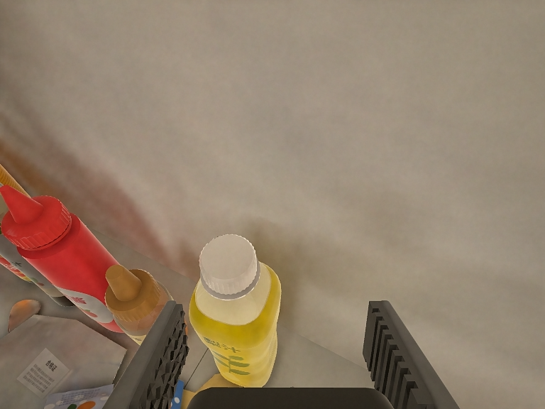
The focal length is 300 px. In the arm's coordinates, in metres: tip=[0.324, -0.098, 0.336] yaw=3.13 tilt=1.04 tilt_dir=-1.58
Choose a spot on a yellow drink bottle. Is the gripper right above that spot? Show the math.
Yellow drink bottle: at (235, 319)
Going straight down, the gripper lands at: (272, 408)
Error right in the image ≈ -0.023 m
Error up in the image ≈ 0.025 m
Image right, in the arm's axes = (cos(yaw), sin(yaw)) = (cos(3.13), sin(3.13)) = (-1.000, 0.012)
Image up, in the arm's axes = (-sin(yaw), cos(yaw)) = (-0.012, -1.000)
Move = error right × image right + error up × image up = -0.023 × (-1.000, 0.012) + 0.025 × (-0.012, -1.000) = (0.023, -0.025) m
Goal = tip + move = (0.324, -0.098) + (0.023, -0.025) = (0.347, -0.123) m
Distance to move = √(0.023² + (-0.025)²) = 0.034 m
Lined up (within 0.02 m)? 0.034 ≥ 0.02, so no
